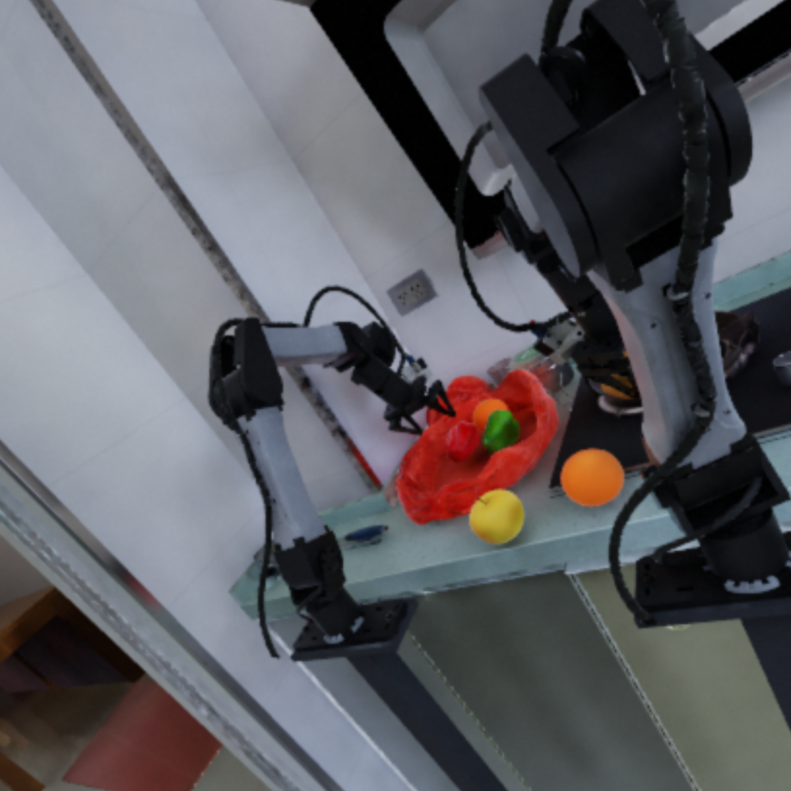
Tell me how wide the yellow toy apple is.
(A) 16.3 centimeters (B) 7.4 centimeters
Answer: (B) 7.4 centimeters
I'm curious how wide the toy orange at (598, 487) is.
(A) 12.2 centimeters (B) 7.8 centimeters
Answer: (B) 7.8 centimeters
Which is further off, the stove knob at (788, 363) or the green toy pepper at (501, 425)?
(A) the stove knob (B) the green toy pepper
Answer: (B) the green toy pepper
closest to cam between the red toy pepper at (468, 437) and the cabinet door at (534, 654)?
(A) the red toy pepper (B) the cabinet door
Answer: (B) the cabinet door
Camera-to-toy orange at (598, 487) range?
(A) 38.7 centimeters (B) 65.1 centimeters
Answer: (B) 65.1 centimeters
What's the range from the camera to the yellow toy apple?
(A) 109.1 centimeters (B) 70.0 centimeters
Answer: (B) 70.0 centimeters
